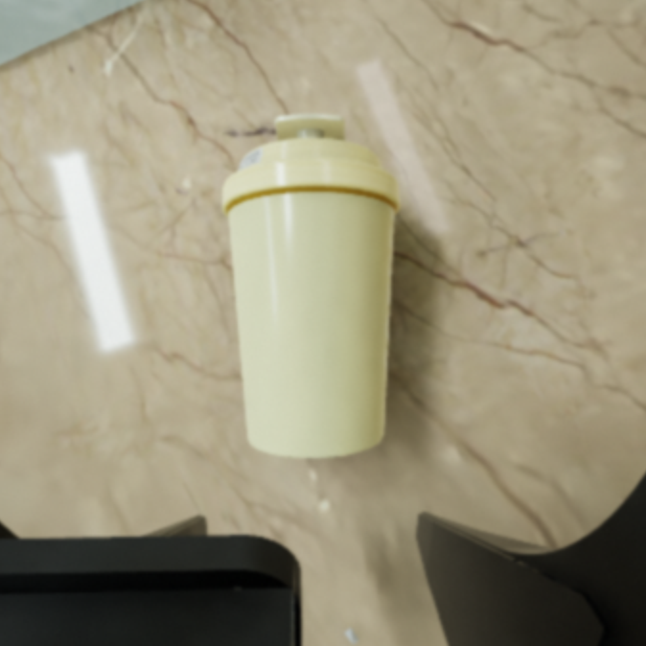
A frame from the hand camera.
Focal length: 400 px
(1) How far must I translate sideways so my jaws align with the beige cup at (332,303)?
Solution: right 0.9cm
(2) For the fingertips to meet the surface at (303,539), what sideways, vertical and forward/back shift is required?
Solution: left 0.6cm / down 8.2cm / forward 5.9cm
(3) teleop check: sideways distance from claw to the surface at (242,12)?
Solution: left 4.7cm
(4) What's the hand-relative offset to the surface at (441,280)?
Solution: right 8.0cm / up 4.5cm / forward 13.0cm
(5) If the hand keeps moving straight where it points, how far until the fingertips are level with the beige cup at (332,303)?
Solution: approx. 5.2cm
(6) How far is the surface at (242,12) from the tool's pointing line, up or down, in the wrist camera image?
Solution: up 21.2cm
